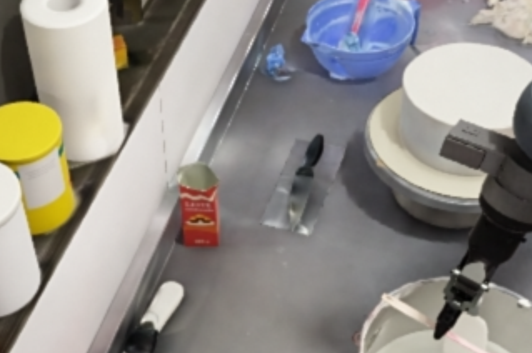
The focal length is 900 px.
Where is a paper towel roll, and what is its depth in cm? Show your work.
Pixel: (85, 84)
Edges: (35, 77), (114, 61)
Size in the image = √((114 − 35)² + (77 − 61)²) = 81 px
Actual size ≈ 9.7 cm
Distance = focal length × actual size ÷ size in the image = 900 × 9.7 ÷ 81 = 107.8 cm
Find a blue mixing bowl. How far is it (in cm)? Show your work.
Pixel: (327, 22)
Edges: (306, 26), (415, 44)
Size in the image = √((415 − 306)² + (44 − 26)²) = 110 px
Actual size ≈ 22.3 cm
Distance = focal length × actual size ÷ size in the image = 900 × 22.3 ÷ 110 = 182.5 cm
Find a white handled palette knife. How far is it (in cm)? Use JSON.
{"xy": [169, 298], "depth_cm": 134.4}
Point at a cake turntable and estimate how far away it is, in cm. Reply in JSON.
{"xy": [451, 215], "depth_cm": 142.5}
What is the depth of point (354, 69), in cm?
163.7
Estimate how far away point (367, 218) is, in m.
1.46
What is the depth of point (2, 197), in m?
0.91
